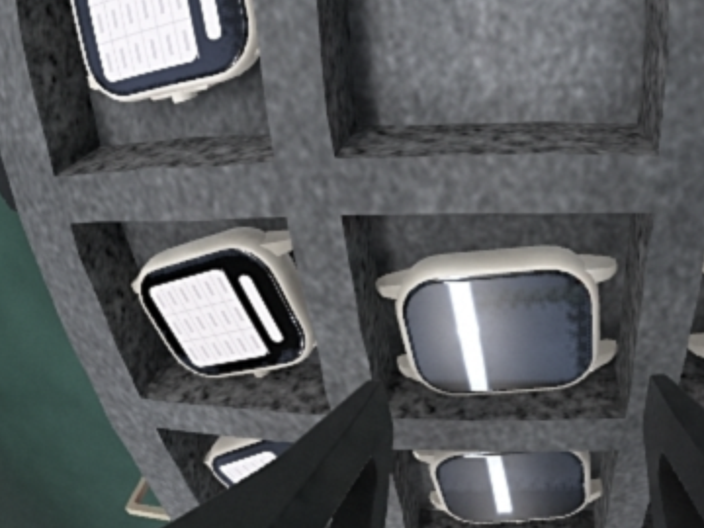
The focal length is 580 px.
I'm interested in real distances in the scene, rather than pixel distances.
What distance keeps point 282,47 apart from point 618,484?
0.14 meters

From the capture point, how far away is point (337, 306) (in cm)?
12.8

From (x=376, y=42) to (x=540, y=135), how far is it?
0.130 feet

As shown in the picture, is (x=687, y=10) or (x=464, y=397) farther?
(x=464, y=397)

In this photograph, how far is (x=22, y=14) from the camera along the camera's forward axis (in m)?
0.11

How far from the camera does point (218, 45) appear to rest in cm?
11.2

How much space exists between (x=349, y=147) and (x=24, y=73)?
81 mm

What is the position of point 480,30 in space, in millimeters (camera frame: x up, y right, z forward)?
(47, 24, 109)

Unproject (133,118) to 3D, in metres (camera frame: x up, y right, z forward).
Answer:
(0.036, -0.057, 0.140)

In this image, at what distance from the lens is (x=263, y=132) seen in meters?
0.13

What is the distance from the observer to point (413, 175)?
0.11m

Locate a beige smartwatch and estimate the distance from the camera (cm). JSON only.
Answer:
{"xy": [491, 345], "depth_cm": 13.2}

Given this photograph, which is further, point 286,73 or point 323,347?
point 323,347

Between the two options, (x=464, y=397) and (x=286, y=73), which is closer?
(x=286, y=73)

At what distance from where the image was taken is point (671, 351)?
4.46 inches

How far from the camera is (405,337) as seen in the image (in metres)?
0.14

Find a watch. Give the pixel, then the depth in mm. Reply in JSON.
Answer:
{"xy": [251, 311], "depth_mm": 145}

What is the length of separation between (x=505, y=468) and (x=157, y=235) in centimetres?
11.7

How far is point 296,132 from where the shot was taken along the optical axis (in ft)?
0.36
